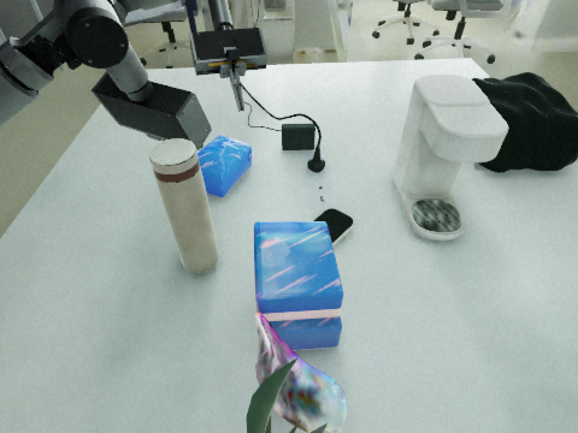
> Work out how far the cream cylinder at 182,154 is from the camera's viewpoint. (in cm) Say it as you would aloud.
forty-five centimetres
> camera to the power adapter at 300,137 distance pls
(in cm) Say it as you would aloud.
eighty-two centimetres
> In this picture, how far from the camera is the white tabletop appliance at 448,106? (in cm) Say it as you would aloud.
fifty-six centimetres
